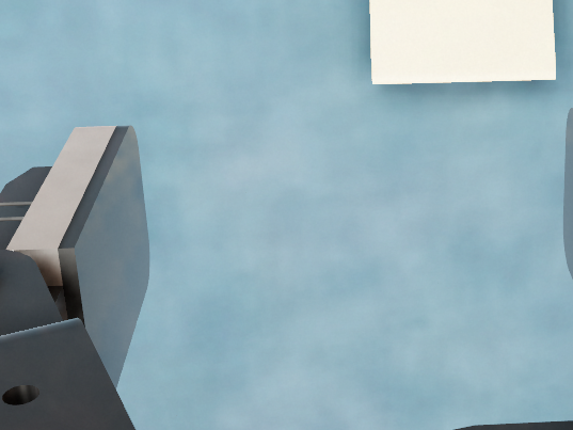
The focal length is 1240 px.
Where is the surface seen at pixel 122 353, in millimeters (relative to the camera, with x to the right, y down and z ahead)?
(-19, 16, 144)

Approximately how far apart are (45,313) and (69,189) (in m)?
0.03

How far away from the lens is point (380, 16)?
0.709ft

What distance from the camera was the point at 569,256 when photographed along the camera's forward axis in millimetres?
157

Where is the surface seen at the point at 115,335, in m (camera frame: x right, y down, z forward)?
(-0.019, 0.013, 0.140)

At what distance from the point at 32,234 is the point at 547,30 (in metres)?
0.12

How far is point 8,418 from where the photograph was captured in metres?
0.09

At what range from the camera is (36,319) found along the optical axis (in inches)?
4.23

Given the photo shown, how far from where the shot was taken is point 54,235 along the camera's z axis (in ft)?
0.41

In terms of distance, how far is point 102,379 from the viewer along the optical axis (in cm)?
8.9

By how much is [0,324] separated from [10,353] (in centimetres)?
1.5

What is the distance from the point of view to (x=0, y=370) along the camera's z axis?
3.56 inches

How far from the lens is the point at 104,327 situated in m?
0.13

